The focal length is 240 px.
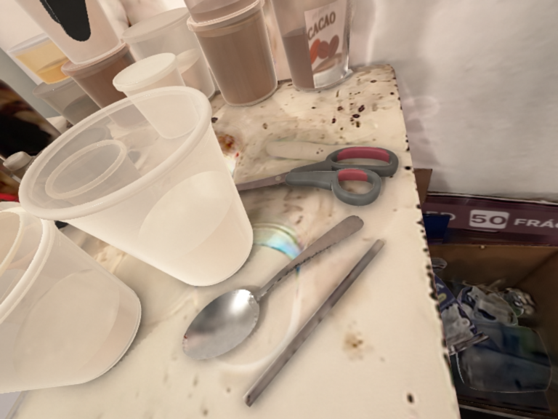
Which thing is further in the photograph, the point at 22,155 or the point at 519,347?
the point at 519,347

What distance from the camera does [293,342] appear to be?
0.17 metres

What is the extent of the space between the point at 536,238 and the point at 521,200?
172 millimetres

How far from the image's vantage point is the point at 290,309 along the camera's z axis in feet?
0.61

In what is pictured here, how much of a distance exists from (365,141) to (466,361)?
2.004 feet

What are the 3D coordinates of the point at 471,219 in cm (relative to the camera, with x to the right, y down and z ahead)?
(51.1, 2.6, 64.5)

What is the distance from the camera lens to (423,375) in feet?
0.48

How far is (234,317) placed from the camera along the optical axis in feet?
0.62

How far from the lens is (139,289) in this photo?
0.23 meters

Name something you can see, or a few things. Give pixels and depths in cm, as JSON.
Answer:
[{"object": "clear cup", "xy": [143, 148], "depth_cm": 19.7}, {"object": "metal spoon", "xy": [213, 339], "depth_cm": 18.1}, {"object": "thin rod", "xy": [266, 379], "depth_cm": 15.6}]

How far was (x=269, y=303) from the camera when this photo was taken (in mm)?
193

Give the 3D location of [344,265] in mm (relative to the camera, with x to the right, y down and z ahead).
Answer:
(53, 45, 198)

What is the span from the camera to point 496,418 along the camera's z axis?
25.46 inches

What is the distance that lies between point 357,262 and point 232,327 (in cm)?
11.1

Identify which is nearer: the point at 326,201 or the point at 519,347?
the point at 326,201

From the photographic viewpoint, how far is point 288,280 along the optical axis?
0.20 metres

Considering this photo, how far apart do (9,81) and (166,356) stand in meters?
0.85

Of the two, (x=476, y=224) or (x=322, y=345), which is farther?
(x=476, y=224)
